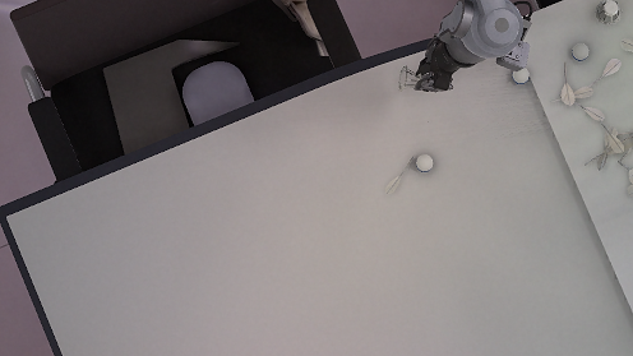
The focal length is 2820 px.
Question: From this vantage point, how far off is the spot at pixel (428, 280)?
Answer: 449cm

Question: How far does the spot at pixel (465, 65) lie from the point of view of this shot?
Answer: 430cm

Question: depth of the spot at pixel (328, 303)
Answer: 449cm

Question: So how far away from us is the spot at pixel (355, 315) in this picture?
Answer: 448cm

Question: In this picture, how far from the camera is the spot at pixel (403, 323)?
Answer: 448cm

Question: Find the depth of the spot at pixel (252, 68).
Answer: 483cm

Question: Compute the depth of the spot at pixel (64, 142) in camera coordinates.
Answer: 460cm

